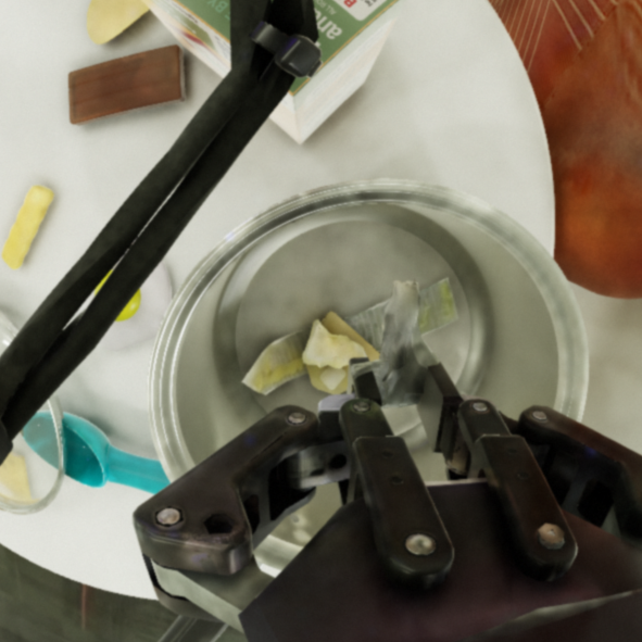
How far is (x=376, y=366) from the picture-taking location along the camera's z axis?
0.150 m

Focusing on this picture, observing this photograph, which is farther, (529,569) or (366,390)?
(366,390)

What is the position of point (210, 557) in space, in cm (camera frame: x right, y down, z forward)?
(-2.0, 4.3, 6.8)

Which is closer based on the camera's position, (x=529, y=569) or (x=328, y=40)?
(x=529, y=569)

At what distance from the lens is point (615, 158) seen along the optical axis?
0.190 m

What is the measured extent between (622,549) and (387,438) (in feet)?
0.197

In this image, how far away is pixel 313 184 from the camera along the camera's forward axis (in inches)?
8.87

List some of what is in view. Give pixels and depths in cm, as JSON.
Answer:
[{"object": "brown bar", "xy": [147, 86], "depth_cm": 19.6}, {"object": "toy crinkled chip", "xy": [17, 237], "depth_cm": 21.5}, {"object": "curved translucent strip", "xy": [286, 360], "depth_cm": 24.4}]

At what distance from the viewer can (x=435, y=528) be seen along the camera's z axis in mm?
68

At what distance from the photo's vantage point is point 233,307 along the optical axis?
0.779 feet

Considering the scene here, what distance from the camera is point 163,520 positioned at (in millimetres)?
71

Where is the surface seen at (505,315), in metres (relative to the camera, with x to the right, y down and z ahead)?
(0.097, -0.003, 0.216)

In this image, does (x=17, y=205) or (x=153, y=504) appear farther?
(x=17, y=205)

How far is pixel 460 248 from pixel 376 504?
0.180 m

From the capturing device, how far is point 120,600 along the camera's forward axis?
4.250 ft

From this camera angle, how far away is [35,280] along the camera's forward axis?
0.766ft

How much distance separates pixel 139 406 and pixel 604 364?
1.261 ft

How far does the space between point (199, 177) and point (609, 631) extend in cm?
7.6
